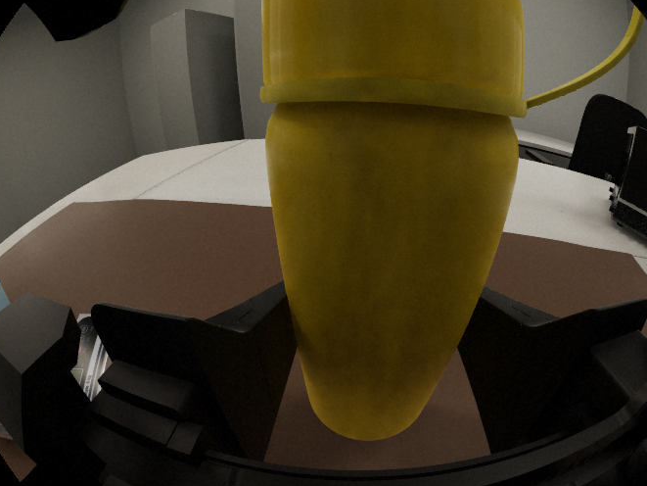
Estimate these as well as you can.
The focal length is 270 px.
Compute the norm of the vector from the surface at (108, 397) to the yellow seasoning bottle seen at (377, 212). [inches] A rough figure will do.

3 inches or so.

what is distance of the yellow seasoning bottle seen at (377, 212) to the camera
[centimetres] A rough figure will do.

Depth: 4 centimetres.

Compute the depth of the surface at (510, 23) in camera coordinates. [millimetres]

Roughly 27 millimetres from the viewpoint.

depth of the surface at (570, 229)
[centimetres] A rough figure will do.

Somewhere near 36 centimetres.

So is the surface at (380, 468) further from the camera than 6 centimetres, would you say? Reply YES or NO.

YES

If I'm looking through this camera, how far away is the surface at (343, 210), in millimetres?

Around 45 millimetres.

